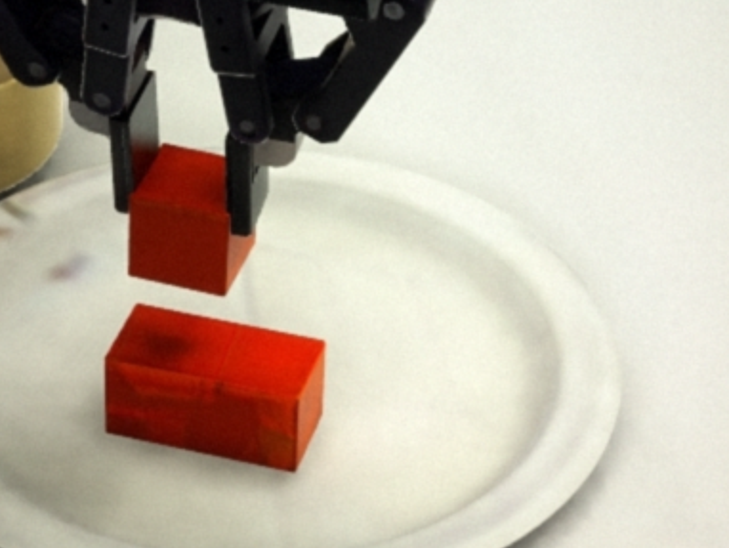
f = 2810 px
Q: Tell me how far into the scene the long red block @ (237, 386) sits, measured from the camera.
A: 79.6 centimeters
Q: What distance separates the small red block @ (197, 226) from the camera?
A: 76.6 centimeters
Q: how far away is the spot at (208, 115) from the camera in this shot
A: 96.7 centimeters
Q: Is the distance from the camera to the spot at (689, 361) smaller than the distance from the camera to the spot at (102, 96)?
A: no
